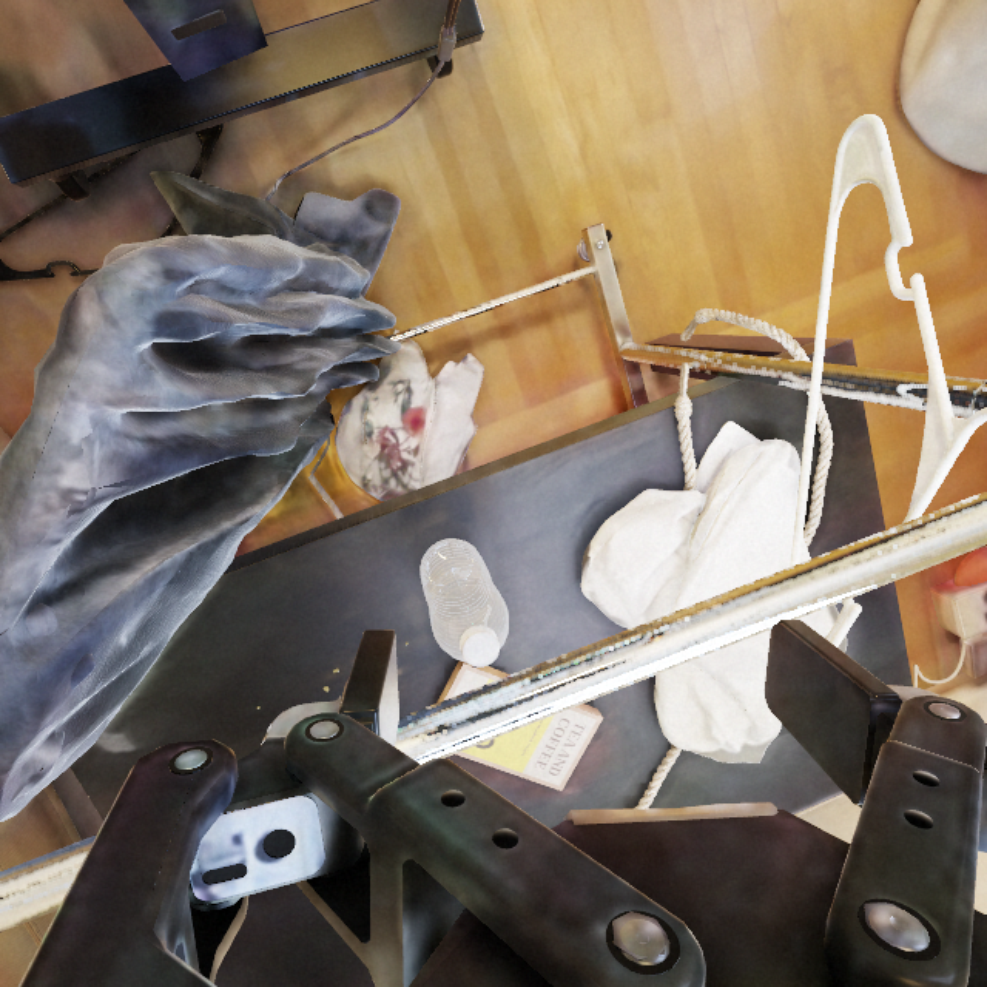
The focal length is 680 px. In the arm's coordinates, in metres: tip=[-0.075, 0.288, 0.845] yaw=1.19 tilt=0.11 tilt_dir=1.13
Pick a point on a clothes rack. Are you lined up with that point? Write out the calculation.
Clothes rack: at (884, 551)
Where the gripper would land: (406, 374)
Offset right in the picture ~ 0.164 m
Offset up in the picture ~ -0.016 m
Picture right, in the arm's axes = (cos(yaw), sin(yaw)) = (cos(1.19), sin(1.19)) = (0.372, 0.928)
Picture up, in the arm's axes = (-sin(yaw), cos(yaw)) = (-0.928, 0.372)
Move = offset right * picture right + offset up * picture up = 0.164 * (0.372, 0.928) + (-0.016) * (-0.928, 0.372) = (0.076, 0.146) m
Target = tip + move = (-0.075, 0.288) + (0.076, 0.146) = (0.001, 0.434) m
Length of the move = sqrt(0.076**2 + 0.146**2) = 0.165 m
Lined up (within 0.02 m)? 0.165 >= 0.02, so no
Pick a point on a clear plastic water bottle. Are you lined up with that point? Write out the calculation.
Clear plastic water bottle: at (448, 577)
Where the gripper would land: (406, 374)
Offset right in the picture ~ 0.009 m
Offset up in the picture ~ -0.135 m
Picture right, in the arm's axes = (cos(yaw), sin(yaw)) = (cos(1.19), sin(1.19)) = (0.372, 0.928)
Picture up, in the arm's axes = (-sin(yaw), cos(yaw)) = (-0.928, 0.372)
Move = offset right * picture right + offset up * picture up = 0.009 * (0.372, 0.928) + (-0.135) * (-0.928, 0.372) = (0.129, -0.042) m
Target = tip + move = (-0.075, 0.288) + (0.129, -0.042) = (0.054, 0.246) m
Length of the move = sqrt(0.129**2 + (-0.042)**2) = 0.136 m
Lined up (within 0.02 m)? 0.136 >= 0.02, so no
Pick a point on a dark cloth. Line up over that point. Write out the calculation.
Dark cloth: at (213, 434)
Where the gripper would land: (406, 374)
Offset right in the picture ~ -0.146 m
Offset up in the picture ~ 0.008 m, ignoring height (the point only appears below the landing spot because of the viewpoint)
Picture right, in the arm's axes = (cos(yaw), sin(yaw)) = (cos(1.19), sin(1.19)) = (0.372, 0.928)
Picture up, in the arm's axes = (-sin(yaw), cos(yaw)) = (-0.928, 0.372)
Move = offset right * picture right + offset up * picture up = -0.146 * (0.372, 0.928) + 0.008 * (-0.928, 0.372) = (-0.062, -0.133) m
Target = tip + move = (-0.075, 0.288) + (-0.062, -0.133) = (-0.137, 0.155) m
Length of the move = sqrt((-0.062)**2 + (-0.133)**2) = 0.147 m
Lined up to begin with (within 0.02 m)? 0.147 >= 0.02, so no
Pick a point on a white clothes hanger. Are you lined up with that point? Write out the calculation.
White clothes hanger: at (862, 158)
Where the gripper would land: (406, 374)
Offset right in the picture ~ 0.277 m
Offset up in the picture ~ 0.185 m
Picture right, in the arm's axes = (cos(yaw), sin(yaw)) = (cos(1.19), sin(1.19)) = (0.372, 0.928)
Picture up, in the arm's axes = (-sin(yaw), cos(yaw)) = (-0.928, 0.372)
Move = offset right * picture right + offset up * picture up = 0.277 * (0.372, 0.928) + 0.185 * (-0.928, 0.372) = (-0.069, 0.326) m
Target = tip + move = (-0.075, 0.288) + (-0.069, 0.326) = (-0.144, 0.614) m
Length of the move = sqrt((-0.069)**2 + 0.326**2) = 0.333 m
Lined up (within 0.02 m)? 0.333 >= 0.02, so no
